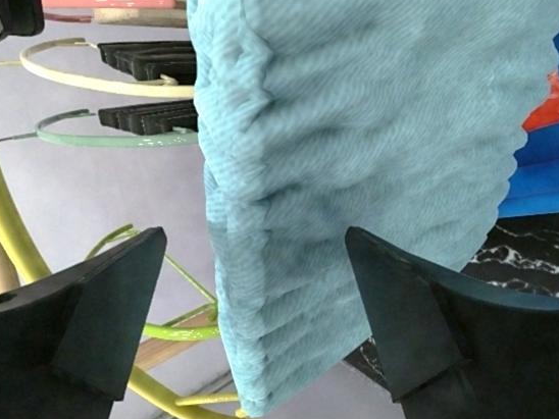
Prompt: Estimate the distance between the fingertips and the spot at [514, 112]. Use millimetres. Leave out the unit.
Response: 174

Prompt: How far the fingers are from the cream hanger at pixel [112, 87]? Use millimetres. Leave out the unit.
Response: 239

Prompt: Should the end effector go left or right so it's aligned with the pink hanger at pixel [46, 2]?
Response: left

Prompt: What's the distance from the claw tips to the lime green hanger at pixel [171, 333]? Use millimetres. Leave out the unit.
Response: 207

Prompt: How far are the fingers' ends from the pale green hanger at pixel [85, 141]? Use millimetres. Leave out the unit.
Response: 262

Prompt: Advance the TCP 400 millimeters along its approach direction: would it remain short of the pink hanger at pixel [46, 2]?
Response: No.

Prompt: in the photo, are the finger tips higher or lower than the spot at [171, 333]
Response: Higher.

